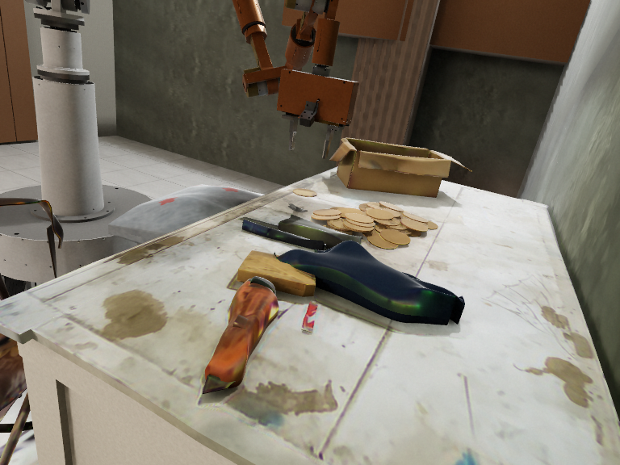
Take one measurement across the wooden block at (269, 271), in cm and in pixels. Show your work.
Physical size ≈ 10.1 cm
Edges: (241, 264), (315, 282)
Apparent size = √((315 − 241)² + (282 − 264)²) = 76 px
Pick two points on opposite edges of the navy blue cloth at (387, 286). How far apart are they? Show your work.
Physical size ≈ 23.1 cm
Edges: (301, 249), (459, 318)
Apparent size = √((459 − 301)² + (318 − 249)²) = 172 px
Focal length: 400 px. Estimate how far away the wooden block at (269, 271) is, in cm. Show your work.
Depth = focal length × physical size / apparent size = 400 × 10.1 / 76 = 53.2 cm
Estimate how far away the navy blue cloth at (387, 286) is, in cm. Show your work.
Depth = focal length × physical size / apparent size = 400 × 23.1 / 172 = 53.7 cm
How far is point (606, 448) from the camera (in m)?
0.361
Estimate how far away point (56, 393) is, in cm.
42.3
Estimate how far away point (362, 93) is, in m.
2.675
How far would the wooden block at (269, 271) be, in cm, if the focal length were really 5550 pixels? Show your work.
Depth = focal length × physical size / apparent size = 5550 × 10.1 / 76 = 737.6 cm
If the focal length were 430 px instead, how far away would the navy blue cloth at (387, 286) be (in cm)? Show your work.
Depth = focal length × physical size / apparent size = 430 × 23.1 / 172 = 57.8 cm
